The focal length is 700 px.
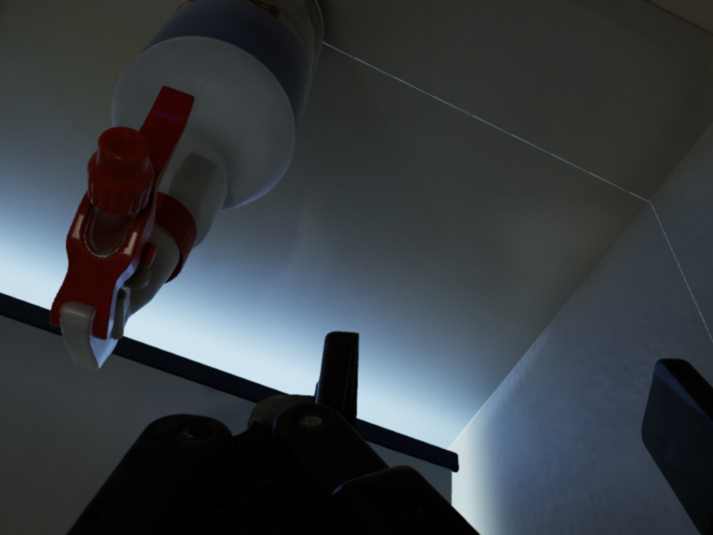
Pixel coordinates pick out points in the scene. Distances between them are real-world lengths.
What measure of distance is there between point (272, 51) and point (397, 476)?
0.924 ft

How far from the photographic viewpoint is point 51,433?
51.7cm

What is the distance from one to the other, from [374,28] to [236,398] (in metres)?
0.33

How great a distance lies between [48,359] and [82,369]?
2.7 cm

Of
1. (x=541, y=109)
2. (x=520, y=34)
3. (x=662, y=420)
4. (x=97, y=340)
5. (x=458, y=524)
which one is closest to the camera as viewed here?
(x=458, y=524)

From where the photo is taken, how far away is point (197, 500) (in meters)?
0.11

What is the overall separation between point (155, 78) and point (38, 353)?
335 millimetres

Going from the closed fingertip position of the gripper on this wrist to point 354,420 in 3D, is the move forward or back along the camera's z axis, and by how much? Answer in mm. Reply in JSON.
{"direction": "back", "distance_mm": 43}

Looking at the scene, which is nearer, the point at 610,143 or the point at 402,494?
the point at 402,494

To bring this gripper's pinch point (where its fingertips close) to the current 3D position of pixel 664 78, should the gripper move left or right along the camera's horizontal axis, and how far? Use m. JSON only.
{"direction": "right", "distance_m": 0.170}

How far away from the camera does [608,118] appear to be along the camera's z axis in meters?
0.48

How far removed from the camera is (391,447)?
64.2 cm

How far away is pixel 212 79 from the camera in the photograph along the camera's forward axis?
1.001 ft

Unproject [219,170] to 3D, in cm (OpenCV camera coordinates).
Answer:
(-5.7, -4.0, 29.5)

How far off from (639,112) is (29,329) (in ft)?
1.60

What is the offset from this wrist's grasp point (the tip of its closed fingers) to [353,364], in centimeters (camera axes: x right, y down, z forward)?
(-3.5, -0.4, -2.6)

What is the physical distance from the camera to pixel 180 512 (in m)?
0.10

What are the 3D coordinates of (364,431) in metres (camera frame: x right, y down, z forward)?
(0.007, 0.149, 0.640)

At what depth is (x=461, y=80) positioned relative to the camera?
47.1 centimetres

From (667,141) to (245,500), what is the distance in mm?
462

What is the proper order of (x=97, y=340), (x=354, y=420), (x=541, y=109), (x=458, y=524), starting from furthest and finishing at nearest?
(x=541, y=109) > (x=97, y=340) > (x=354, y=420) > (x=458, y=524)

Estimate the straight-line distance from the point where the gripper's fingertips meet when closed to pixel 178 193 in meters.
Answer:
0.15

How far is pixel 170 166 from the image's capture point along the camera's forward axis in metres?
0.28

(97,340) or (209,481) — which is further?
(97,340)

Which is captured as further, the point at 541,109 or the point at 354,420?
the point at 541,109

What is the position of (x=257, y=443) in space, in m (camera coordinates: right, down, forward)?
(-0.017, 0.030, 0.119)

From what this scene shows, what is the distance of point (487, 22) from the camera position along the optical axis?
446mm
